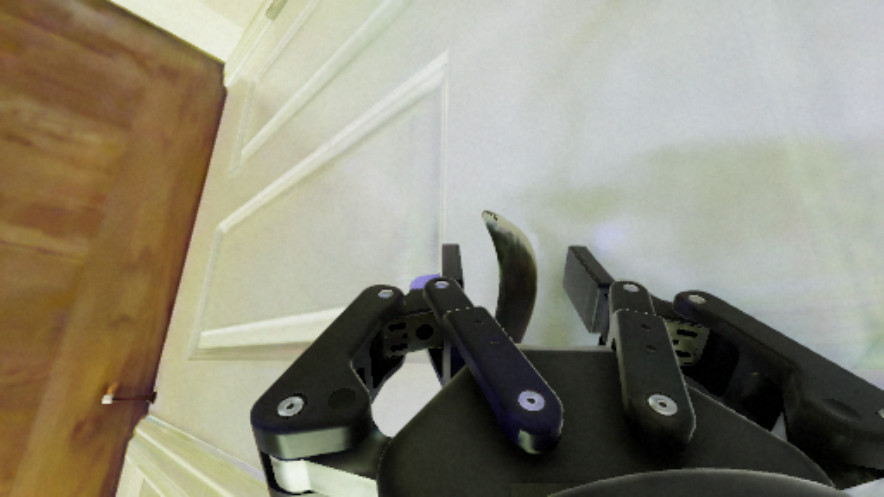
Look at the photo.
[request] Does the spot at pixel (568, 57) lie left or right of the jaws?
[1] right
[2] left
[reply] 1
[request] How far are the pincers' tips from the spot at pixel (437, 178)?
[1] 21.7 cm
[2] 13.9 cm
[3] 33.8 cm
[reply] 2
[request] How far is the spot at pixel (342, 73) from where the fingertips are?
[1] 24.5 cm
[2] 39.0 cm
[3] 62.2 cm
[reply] 2
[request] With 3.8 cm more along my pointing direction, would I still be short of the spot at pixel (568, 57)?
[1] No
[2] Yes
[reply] 2
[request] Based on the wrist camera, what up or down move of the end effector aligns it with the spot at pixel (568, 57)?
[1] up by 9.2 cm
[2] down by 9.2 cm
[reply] 1
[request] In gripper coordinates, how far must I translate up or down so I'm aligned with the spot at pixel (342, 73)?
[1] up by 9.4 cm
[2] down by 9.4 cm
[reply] 1
